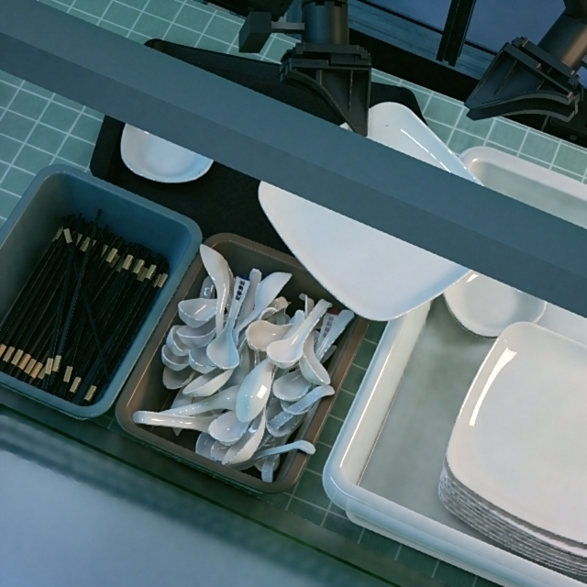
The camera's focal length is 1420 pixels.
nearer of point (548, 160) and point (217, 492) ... Point (217, 492).
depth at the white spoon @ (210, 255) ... 1.73 m.
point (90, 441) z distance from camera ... 1.73 m.
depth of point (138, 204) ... 1.79 m.
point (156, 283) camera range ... 1.83 m.
